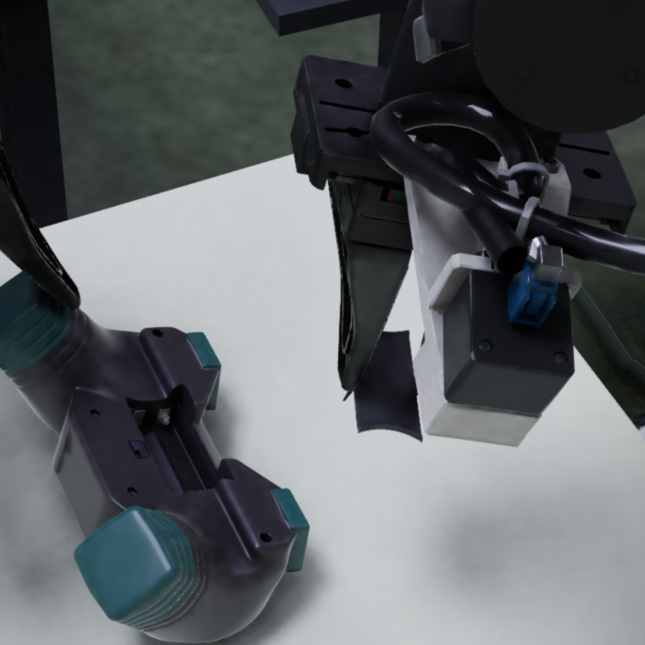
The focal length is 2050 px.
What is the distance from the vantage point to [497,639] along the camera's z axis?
0.73 m

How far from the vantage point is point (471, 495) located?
0.78 meters

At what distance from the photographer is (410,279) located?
0.86 m

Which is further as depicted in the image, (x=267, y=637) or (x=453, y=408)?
(x=267, y=637)

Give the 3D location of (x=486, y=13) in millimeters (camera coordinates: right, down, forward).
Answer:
(41, -77, 507)

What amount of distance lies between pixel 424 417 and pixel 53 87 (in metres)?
0.74

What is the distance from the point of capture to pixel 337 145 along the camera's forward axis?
0.60 m

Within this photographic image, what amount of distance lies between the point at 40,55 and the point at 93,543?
62.4 cm

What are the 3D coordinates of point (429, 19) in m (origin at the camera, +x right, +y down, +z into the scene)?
(0.027, -0.076, 0.516)

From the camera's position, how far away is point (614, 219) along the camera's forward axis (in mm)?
622

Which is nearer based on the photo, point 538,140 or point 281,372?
point 538,140

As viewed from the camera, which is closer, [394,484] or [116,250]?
[394,484]

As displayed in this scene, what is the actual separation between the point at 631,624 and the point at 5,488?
238 mm

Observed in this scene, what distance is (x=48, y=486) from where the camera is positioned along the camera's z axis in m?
0.78

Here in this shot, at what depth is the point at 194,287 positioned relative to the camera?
852 mm

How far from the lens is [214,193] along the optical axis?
2.929 ft

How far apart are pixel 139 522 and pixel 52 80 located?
25.10 inches
